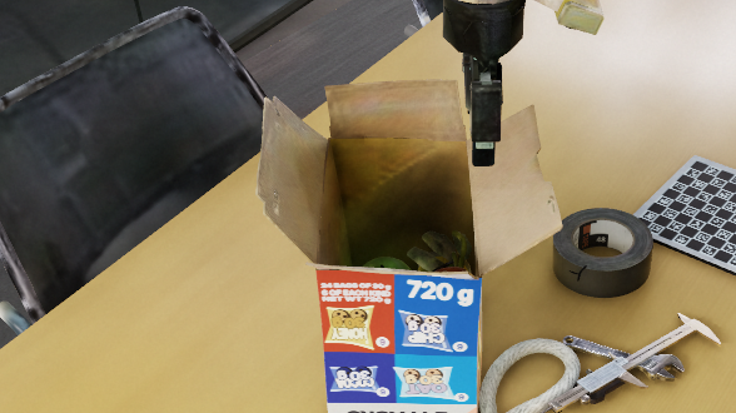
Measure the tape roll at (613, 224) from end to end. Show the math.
Real size ~ 12.4 cm
Endpoints: (552, 252), (652, 252)
Size in pixels = 652 - 552 = 100 px
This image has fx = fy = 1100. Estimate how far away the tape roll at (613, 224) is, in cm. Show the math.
Distance = focal length * real size / size in pixels = 1100 * 12.4 / 100 = 136.4 cm
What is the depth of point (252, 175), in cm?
161.3
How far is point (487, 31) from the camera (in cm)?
98.1
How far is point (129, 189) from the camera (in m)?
1.555
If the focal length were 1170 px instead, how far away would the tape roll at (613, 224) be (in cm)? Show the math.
Distance = focal length * real size / size in pixels = 1170 * 12.4 / 100 = 145.1 cm
